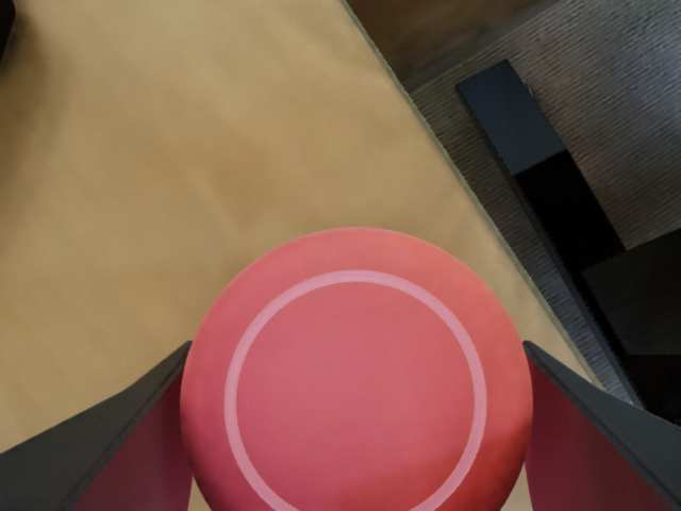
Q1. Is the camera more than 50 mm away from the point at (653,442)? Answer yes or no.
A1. yes

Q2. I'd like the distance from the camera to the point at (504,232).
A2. The depth of the point at (504,232) is 982 mm.

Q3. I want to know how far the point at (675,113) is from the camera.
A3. Relative to the camera, the point at (675,113) sits at a depth of 993 mm.

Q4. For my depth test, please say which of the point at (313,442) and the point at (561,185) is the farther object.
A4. In this photo, of the point at (313,442) and the point at (561,185), the more distant one is the point at (561,185).

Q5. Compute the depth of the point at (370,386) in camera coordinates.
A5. In camera coordinates, the point at (370,386) has a depth of 118 mm.

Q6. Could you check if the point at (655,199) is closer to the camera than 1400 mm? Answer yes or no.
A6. yes

